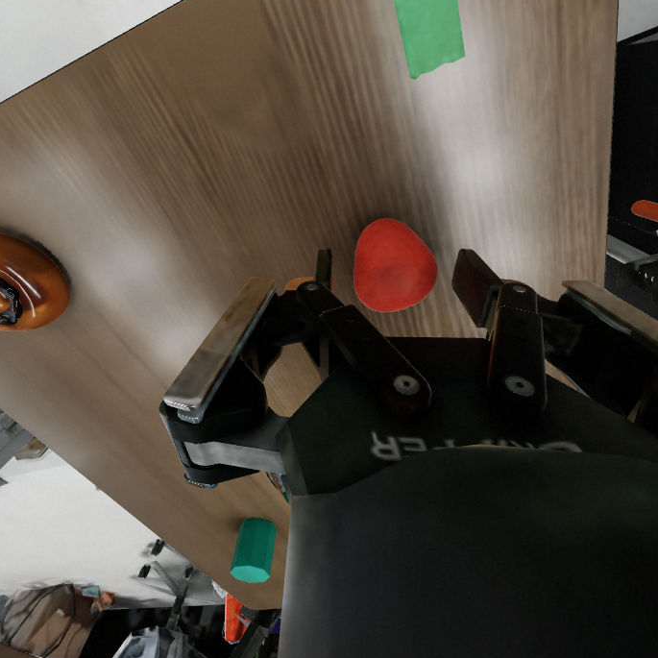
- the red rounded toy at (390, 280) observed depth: 14.4 cm
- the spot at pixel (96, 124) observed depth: 13.9 cm
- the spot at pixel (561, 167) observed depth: 14.9 cm
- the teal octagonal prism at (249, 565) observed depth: 33.9 cm
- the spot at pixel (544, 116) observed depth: 13.5 cm
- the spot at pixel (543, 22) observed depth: 11.4 cm
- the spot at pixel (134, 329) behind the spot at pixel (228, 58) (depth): 9.6 cm
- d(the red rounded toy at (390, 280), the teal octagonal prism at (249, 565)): 32.4 cm
